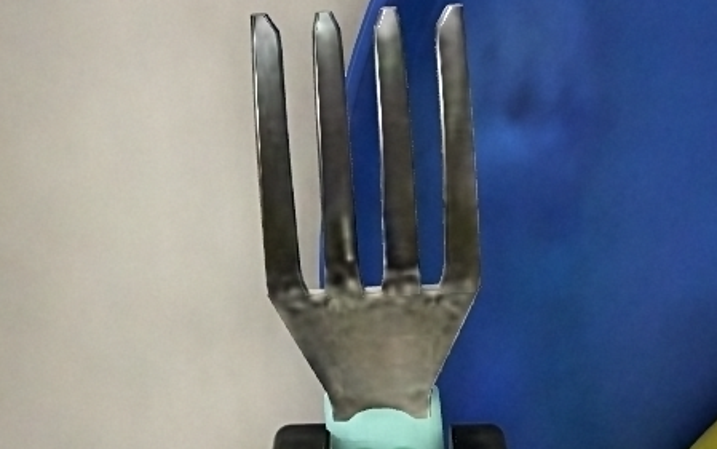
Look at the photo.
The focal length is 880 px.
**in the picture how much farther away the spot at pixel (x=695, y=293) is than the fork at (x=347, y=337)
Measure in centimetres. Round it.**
about 6 centimeters

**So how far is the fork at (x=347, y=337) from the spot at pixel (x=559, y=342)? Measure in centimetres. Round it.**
about 8 centimeters

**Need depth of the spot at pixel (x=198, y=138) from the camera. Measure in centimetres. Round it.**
about 16 centimeters

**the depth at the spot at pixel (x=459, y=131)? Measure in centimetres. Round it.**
about 9 centimeters

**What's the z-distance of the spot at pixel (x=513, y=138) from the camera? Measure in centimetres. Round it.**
about 15 centimeters

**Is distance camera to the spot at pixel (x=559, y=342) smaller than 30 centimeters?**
yes

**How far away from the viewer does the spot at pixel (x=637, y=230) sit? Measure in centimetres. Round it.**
about 15 centimeters

